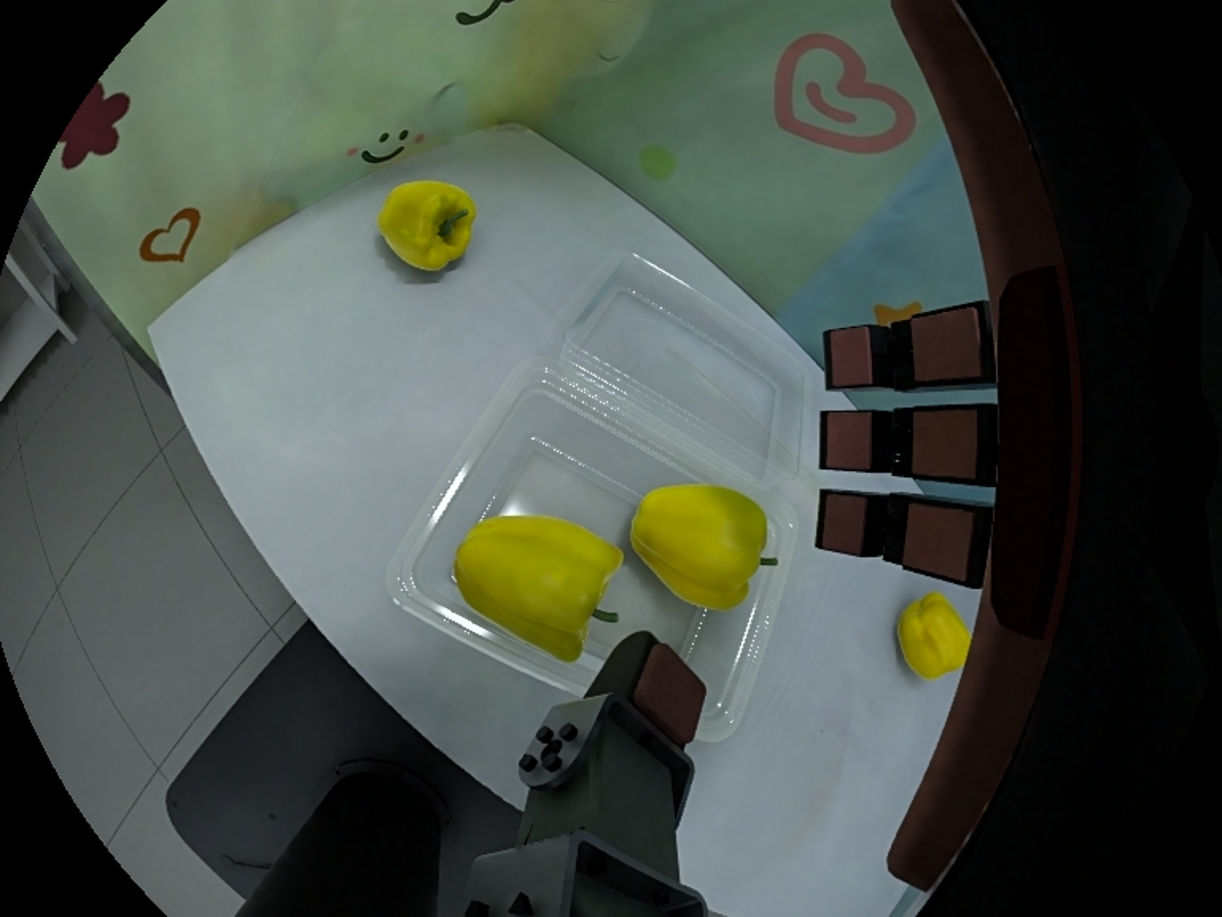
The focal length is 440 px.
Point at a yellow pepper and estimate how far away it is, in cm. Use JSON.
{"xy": [532, 558], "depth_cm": 21.3}
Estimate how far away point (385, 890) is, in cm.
19.6
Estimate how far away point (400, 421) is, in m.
0.283
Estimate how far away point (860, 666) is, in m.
0.331
